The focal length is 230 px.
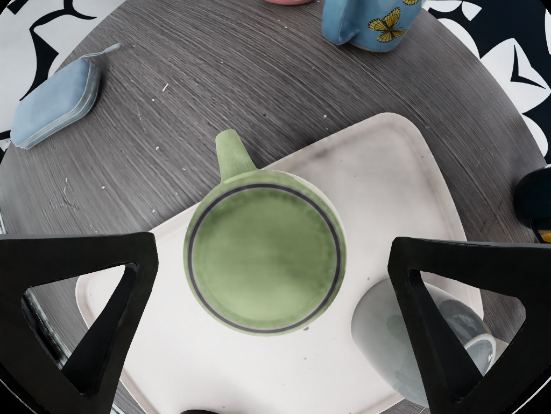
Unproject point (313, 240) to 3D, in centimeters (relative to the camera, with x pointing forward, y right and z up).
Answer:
(7.8, 1.3, -1.1)

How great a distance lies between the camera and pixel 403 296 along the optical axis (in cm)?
6.9

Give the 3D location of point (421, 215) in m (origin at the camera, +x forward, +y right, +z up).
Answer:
(0.181, 0.132, -0.008)

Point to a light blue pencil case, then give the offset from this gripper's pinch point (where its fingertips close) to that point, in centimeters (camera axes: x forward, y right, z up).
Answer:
[75,101], offset (8.4, -21.7, 13.1)

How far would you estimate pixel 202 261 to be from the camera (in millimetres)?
77

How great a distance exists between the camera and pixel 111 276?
0.177 m

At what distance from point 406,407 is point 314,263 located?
27.5cm

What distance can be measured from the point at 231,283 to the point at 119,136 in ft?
0.691

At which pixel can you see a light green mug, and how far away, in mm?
(281, 245), 78 mm

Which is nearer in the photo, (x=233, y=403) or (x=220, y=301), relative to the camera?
(x=220, y=301)

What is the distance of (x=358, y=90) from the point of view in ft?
0.641

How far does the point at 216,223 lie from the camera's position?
0.078m

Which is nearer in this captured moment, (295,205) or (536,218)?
(295,205)

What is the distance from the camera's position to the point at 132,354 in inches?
6.71

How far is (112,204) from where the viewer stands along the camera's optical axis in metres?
0.188

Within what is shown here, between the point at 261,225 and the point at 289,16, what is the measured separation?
25.6 cm

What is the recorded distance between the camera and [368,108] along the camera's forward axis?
0.194 meters

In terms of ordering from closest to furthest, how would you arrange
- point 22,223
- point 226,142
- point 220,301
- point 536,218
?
1. point 220,301
2. point 226,142
3. point 536,218
4. point 22,223

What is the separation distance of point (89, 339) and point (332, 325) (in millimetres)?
176
